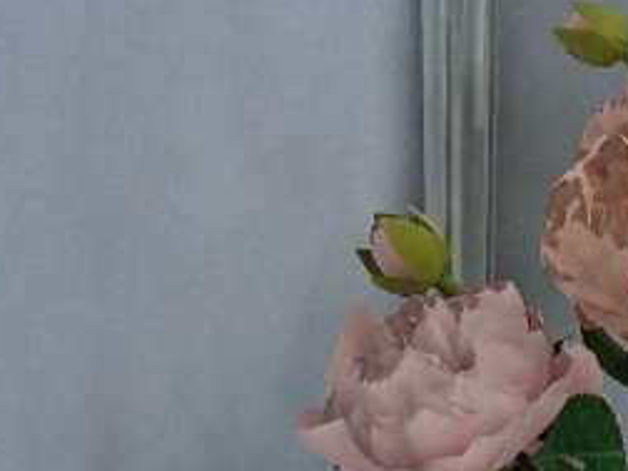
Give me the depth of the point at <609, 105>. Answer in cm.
The depth of the point at <609, 105> is 36.6 cm.
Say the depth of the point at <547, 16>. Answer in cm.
The camera's distance to the point at <547, 16> comes out to 44.1 cm.
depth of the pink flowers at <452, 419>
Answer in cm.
The distance from the camera to the pink flowers at <452, 419> is 22.3 cm.
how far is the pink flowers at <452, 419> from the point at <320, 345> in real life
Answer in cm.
Measured in 3D, the distance from the point at <320, 345> to the pink flowers at <452, 419> is 16.6 cm.
